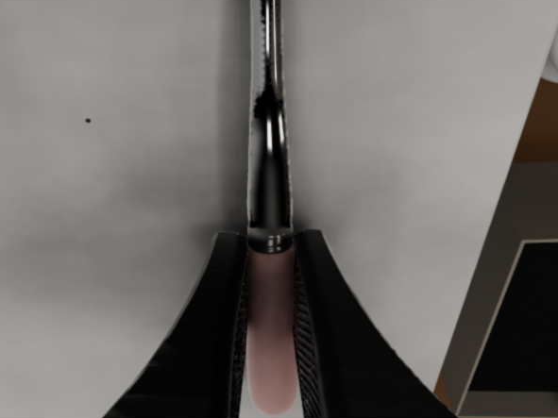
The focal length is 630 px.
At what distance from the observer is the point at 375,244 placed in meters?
0.14

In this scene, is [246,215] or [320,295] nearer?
[320,295]

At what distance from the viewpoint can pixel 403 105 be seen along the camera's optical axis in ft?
0.40

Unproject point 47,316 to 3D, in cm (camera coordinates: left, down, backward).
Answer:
(5.8, 2.7, -15.4)

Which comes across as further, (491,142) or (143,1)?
(491,142)

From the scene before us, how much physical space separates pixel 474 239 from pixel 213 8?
7.8 centimetres

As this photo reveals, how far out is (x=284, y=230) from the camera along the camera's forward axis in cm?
12.3

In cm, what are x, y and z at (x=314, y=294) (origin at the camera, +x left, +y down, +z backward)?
(-0.6, 1.5, -11.1)

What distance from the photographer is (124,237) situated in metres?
0.14

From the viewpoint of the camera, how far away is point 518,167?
3.452ft

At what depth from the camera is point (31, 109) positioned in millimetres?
118

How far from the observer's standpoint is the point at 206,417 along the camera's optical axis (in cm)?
8.3

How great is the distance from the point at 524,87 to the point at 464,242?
1.55 inches

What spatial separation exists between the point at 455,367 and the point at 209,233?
1.15 meters

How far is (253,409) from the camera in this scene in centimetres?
18.3

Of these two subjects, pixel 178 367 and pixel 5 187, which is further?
pixel 5 187
